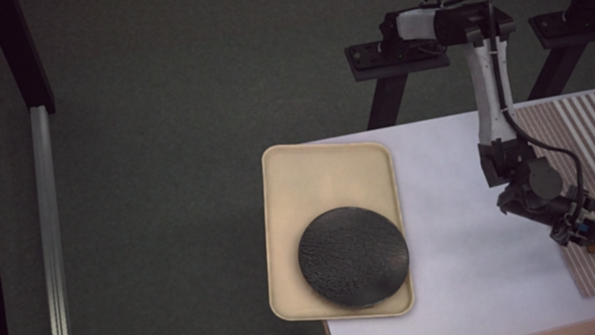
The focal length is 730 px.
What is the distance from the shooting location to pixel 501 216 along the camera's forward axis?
56.94 inches

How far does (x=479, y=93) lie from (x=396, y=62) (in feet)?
1.309

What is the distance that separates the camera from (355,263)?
4.483 ft

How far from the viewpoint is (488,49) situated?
1.214 m

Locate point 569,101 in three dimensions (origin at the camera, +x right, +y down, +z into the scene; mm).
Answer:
(605, -146, 1614)

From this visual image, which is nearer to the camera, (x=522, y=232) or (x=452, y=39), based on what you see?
(x=452, y=39)

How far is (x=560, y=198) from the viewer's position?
48.62 inches

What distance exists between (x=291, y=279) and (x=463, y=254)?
335 millimetres

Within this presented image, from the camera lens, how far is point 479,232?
1.424 m

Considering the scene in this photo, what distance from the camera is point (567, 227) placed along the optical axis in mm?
1170

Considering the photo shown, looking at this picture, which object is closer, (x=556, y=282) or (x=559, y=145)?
(x=556, y=282)

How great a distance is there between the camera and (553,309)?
4.399ft

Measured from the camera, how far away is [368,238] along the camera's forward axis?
4.564 feet

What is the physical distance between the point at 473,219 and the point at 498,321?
0.213m

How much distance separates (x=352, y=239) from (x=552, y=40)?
71.8 cm

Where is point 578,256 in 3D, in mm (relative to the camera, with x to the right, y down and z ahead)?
(543, 171, 1400)

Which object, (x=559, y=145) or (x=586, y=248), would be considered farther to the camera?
(x=559, y=145)
